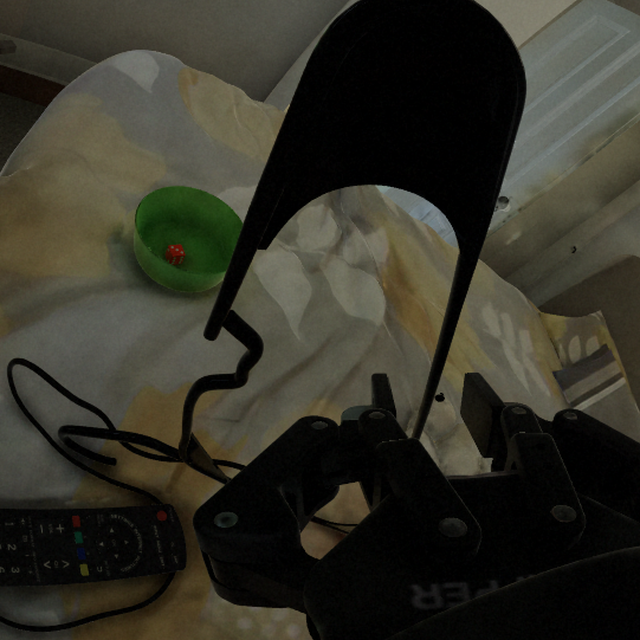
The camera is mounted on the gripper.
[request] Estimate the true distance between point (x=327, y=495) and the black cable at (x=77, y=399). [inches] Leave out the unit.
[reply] 6.0
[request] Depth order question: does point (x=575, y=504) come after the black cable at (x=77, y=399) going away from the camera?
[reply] no
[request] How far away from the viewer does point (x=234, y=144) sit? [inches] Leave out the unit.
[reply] 22.1
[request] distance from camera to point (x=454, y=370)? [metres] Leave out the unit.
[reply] 0.681
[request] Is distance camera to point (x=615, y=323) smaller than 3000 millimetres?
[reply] yes
